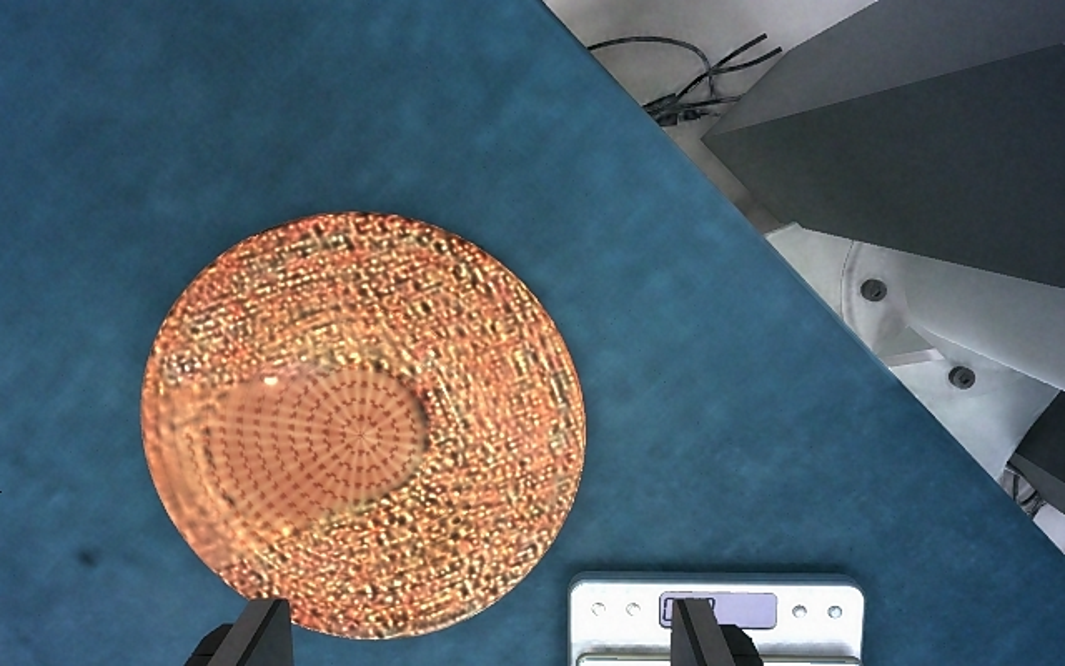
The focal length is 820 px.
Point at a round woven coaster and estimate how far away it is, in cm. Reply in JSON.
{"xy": [450, 468], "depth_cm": 28.6}
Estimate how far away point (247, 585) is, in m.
0.30
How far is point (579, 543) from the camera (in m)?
0.29
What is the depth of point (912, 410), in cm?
28.1
